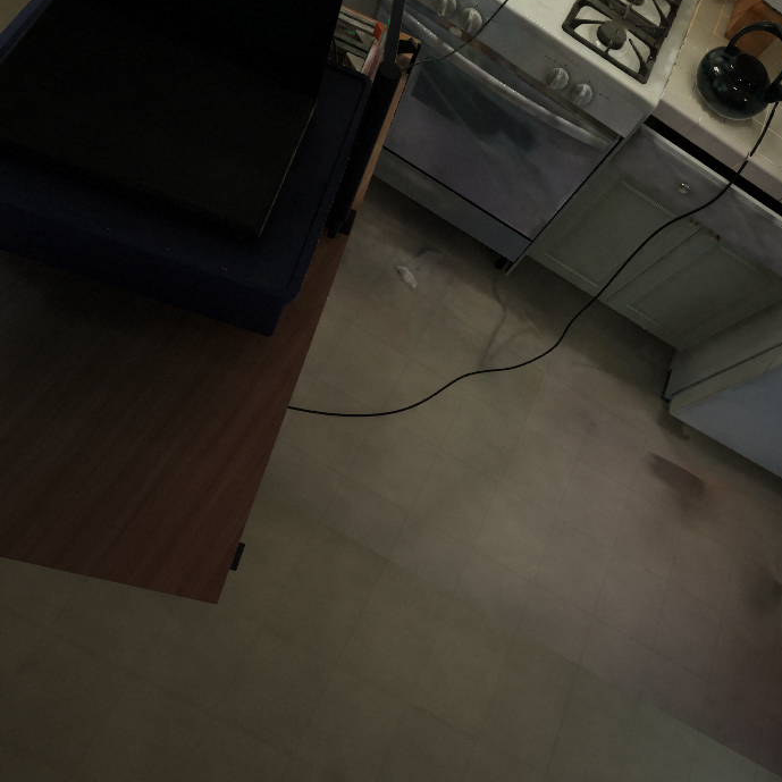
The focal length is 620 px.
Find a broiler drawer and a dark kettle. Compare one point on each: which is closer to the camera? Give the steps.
Broiler drawer: pixel (454, 202), depth: about 207.4 cm
Dark kettle: pixel (721, 85), depth: about 152.8 cm
Depths: 152.8 < 207.4
Closer to the camera: dark kettle
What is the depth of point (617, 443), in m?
2.234
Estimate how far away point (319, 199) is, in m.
0.925
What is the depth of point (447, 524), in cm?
192.6
